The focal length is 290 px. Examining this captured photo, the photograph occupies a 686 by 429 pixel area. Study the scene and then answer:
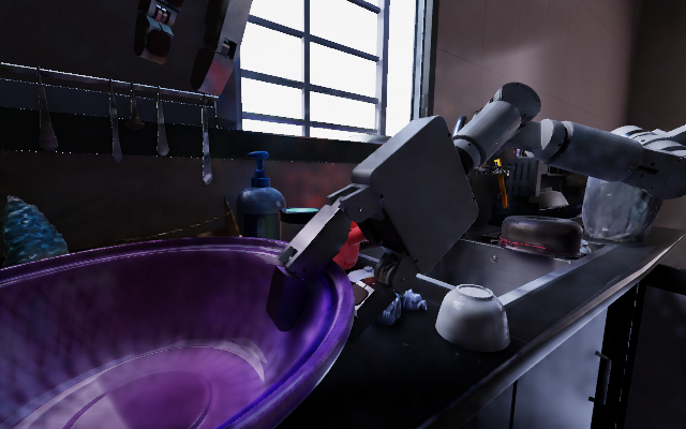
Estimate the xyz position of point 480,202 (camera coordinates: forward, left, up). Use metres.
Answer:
(1.326, -0.621, 0.056)

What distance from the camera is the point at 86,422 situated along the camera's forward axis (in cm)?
23.6

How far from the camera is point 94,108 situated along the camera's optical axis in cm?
54.6

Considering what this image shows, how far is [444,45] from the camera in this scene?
108.4 cm

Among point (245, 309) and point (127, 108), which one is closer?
point (245, 309)

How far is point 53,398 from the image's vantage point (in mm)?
263

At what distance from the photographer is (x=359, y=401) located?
0.29 meters

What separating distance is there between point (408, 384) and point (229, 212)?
0.46 meters

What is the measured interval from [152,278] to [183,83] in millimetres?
464

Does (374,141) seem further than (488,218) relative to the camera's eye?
No

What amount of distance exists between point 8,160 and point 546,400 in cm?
96.1

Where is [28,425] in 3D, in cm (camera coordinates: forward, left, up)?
(23.6, 25.2, -16.9)

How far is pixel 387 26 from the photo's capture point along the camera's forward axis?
1.22 meters

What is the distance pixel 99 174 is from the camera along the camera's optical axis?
552 millimetres

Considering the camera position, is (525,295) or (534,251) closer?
(525,295)

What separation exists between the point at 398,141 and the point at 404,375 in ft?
0.87

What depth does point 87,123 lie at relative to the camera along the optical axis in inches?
20.99
